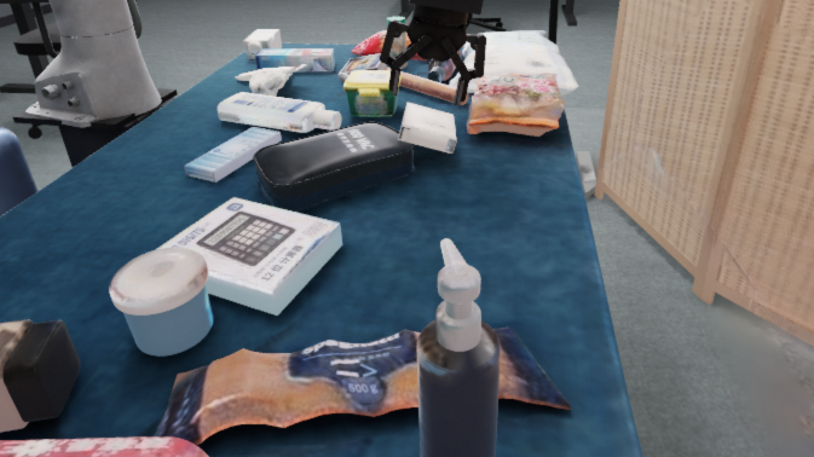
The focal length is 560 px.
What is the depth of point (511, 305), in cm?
52.6
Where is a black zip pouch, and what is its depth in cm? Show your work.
Position in the image: (329, 167)
Edges: (257, 185), (414, 145)
Size in pixels = √((414 - 257)² + (185 - 145)²) = 162 px
Physical size ≈ 20.8 cm
Distance = focal length × physical size / size in pixels = 560 × 20.8 / 162 = 71.9 cm
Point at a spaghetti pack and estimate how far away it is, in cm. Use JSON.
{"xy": [263, 395], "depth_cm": 41.4}
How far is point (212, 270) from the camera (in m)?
0.54
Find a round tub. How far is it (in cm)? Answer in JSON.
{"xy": [150, 333], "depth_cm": 46.4}
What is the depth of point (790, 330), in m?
1.41
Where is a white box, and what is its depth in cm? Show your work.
Position in the image: (427, 131)
Edges: (402, 120), (455, 134)
Size in pixels = √((455 - 402)² + (134 - 120)²) = 55 px
Physical size ≈ 7.5 cm
Distance = focal length × physical size / size in pixels = 560 × 7.5 / 55 = 76.4 cm
